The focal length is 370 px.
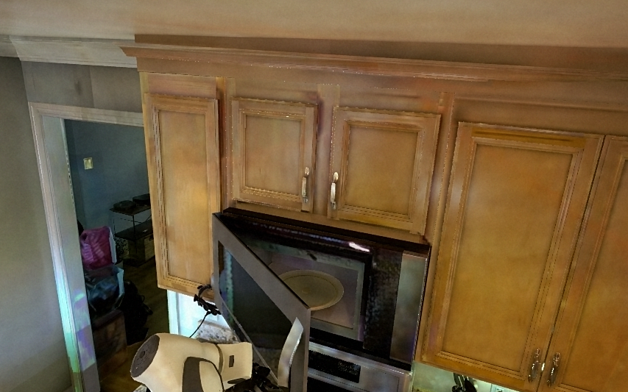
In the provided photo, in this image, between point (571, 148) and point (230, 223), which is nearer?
point (571, 148)

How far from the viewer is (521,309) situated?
1.118 metres

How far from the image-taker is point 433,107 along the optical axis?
1.070 m

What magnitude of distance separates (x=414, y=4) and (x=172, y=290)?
155.1 cm

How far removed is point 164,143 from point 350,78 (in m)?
0.789

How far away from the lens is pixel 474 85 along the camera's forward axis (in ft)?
3.324

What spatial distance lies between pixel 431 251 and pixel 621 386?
65.9 centimetres

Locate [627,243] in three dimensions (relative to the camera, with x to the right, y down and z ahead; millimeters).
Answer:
(838, 126, 966)

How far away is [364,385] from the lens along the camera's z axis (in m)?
1.608

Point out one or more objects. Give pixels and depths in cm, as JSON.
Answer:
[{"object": "cabinet door", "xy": [280, 154], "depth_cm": 130.0}]

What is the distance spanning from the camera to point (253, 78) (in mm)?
1264

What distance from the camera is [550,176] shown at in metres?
0.995

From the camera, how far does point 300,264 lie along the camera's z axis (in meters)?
1.726

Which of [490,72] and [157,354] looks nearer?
[157,354]

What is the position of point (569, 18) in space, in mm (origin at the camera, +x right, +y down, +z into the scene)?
(395, -276, 558)

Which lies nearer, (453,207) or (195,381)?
(195,381)

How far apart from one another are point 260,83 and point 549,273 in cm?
106.6

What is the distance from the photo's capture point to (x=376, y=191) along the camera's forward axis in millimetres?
1202
